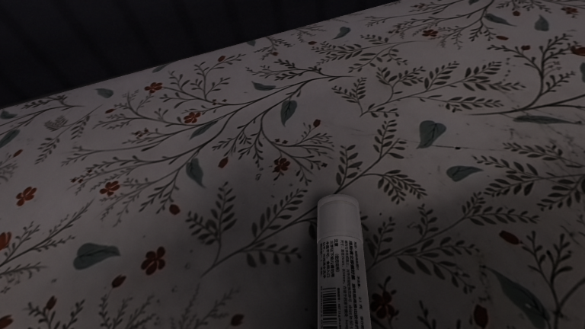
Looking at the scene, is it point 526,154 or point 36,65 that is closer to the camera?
point 526,154

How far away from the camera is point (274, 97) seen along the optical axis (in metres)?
0.256

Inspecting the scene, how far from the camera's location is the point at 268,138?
0.226 metres

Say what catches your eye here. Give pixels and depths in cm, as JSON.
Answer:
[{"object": "glue stick cap", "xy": [332, 221], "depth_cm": 14.9}, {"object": "white glue stick", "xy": [346, 312], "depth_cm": 12.2}]

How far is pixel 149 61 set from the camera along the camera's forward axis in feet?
1.137

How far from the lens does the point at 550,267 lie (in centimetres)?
14.6

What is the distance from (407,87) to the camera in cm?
24.2

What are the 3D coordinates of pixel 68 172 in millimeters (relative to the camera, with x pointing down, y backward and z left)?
(7, -231, 192)

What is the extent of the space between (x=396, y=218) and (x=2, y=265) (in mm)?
270

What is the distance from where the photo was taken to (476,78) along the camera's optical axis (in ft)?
0.781

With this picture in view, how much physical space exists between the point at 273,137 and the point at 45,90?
32.4 cm

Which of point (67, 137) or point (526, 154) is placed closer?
point (526, 154)

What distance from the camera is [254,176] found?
0.205 meters

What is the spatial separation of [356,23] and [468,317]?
0.302m

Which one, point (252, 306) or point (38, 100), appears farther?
point (38, 100)

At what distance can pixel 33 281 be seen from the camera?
0.177m

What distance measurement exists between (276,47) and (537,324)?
0.306 m

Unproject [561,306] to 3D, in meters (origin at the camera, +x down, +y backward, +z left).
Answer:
(0.071, -0.135, -0.135)
